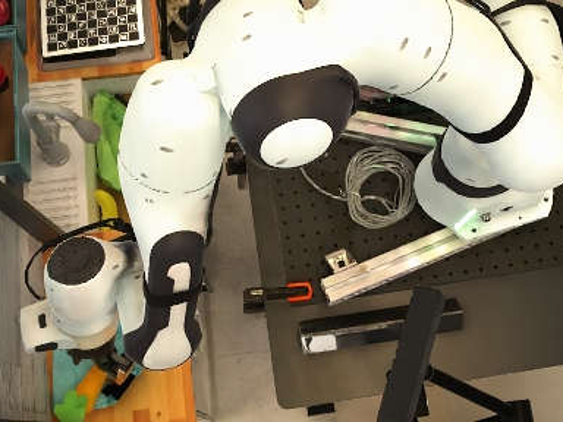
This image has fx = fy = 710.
The camera is separated from the metal bar seen at (349, 331) by 111 centimeters.
The estimated depth of the yellow banana seen at (103, 197) from the camera is 141 centimeters.
Of the spot at (65, 409) and the spot at (543, 176), the shallower in depth is the spot at (543, 176).
The grey faucet seen at (30, 109) sits 117 centimeters from the camera.
Compared with the spot at (427, 326), the spot at (365, 172) is farther from the lens by 38 centimeters.
The yellow banana seen at (103, 197) and the grey faucet seen at (30, 109) are 29 centimeters apart.
